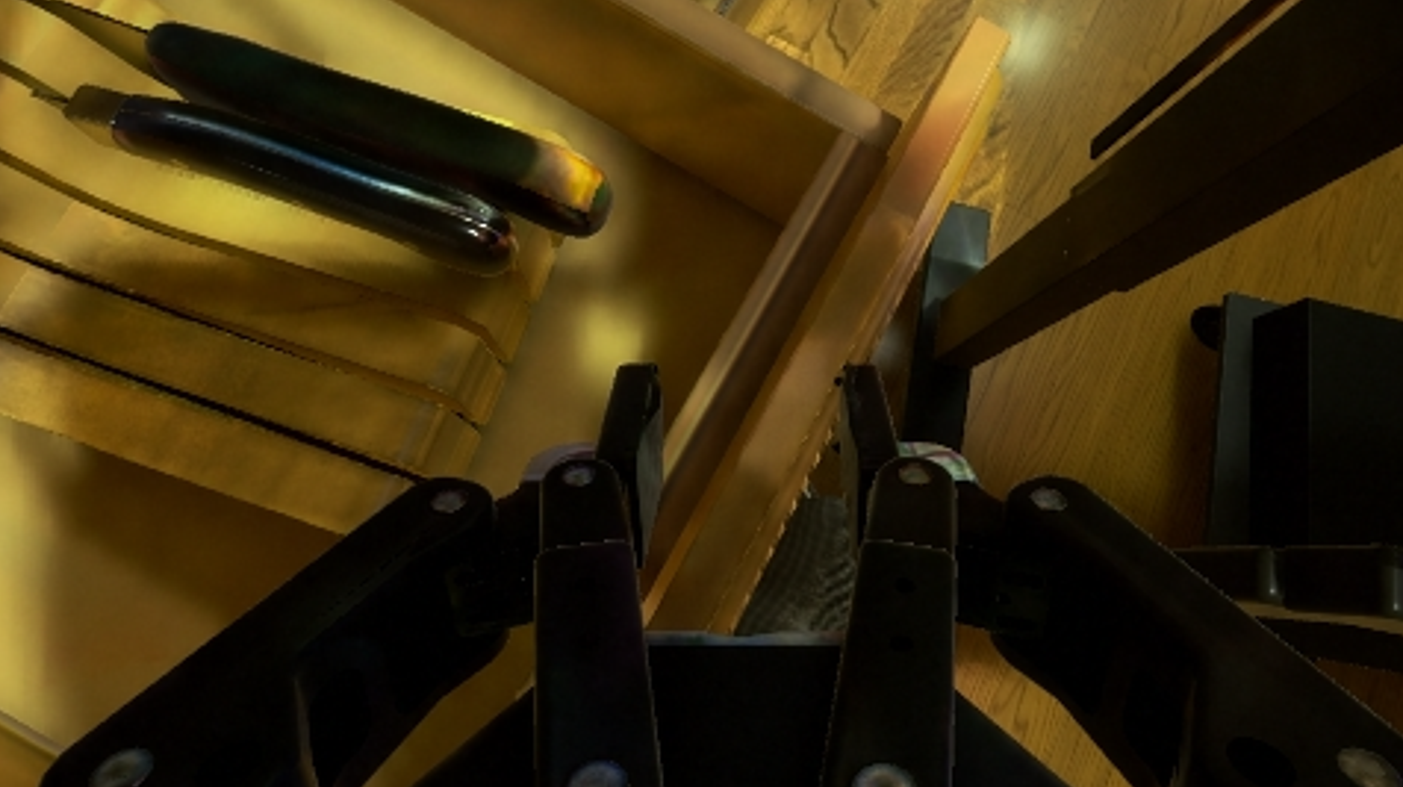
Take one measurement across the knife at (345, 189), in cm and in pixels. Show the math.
Real size ≈ 13.5 cm
Opposite edges: (74, 95), (518, 250)
Apparent size = √((518 - 74)² + (250 - 95)²) = 470 px
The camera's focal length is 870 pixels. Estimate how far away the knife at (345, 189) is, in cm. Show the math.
Distance = focal length × real size / apparent size = 870 × 13.5 / 470 = 25.0 cm
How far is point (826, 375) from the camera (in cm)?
20.1
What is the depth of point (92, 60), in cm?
26.6
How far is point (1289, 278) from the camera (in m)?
1.276
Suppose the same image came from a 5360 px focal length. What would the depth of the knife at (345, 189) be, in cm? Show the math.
Distance = focal length × real size / apparent size = 5360 × 13.5 / 470 = 154.0 cm
